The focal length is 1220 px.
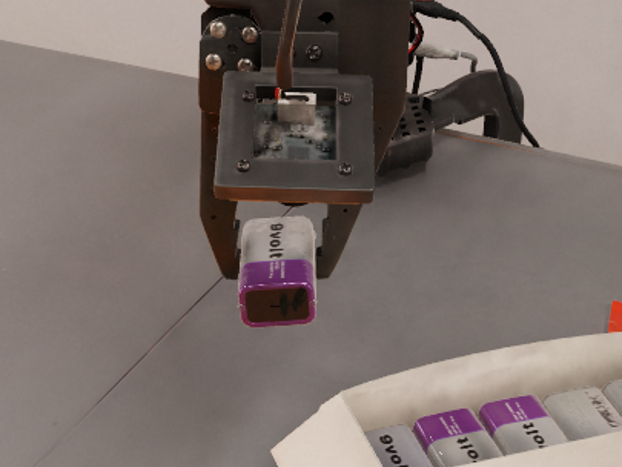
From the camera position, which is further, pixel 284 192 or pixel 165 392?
pixel 165 392

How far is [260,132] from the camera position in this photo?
0.35 metres

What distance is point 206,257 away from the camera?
59.3 cm

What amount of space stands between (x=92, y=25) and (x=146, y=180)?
14.97 inches

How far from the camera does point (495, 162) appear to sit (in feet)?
2.23

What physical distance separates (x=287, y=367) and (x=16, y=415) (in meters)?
0.11

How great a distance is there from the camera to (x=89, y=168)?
0.67 m

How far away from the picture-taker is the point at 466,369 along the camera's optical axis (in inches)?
18.36

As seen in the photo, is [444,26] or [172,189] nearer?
[172,189]

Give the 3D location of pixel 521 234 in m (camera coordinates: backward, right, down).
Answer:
(-0.613, 0.105, 0.000)

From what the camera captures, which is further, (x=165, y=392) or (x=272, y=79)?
(x=165, y=392)

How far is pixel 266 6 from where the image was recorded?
0.37 metres

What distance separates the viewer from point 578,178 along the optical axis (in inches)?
26.09

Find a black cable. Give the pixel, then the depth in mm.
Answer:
[513,105], 679 mm

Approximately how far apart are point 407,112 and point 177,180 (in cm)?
13.2

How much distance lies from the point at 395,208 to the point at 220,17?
10.84 inches

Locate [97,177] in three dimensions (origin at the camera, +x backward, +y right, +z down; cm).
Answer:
(-66.4, -11.6, -3.1)

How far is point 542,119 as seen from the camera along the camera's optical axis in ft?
2.82
